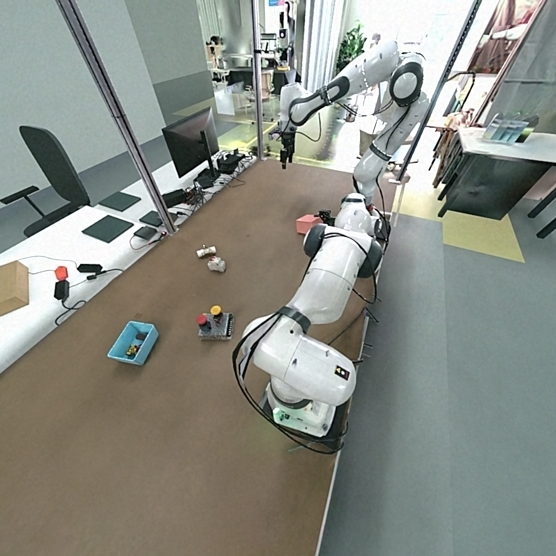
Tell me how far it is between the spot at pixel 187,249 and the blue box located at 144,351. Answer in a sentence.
The segment joining the spot at pixel 187,249 and the blue box located at 144,351 has a length of 61 cm.
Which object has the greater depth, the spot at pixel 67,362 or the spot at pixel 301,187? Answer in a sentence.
Ranking the spot at pixel 67,362 and the spot at pixel 301,187 by depth, the farther comes out as the spot at pixel 301,187.
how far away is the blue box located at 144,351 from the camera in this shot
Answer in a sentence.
The range from the camera to the blue box located at 144,351 is 80 cm.
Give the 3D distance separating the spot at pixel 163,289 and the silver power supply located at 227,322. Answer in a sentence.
The actual distance between the spot at pixel 163,289 and the silver power supply located at 227,322 is close to 40 cm.
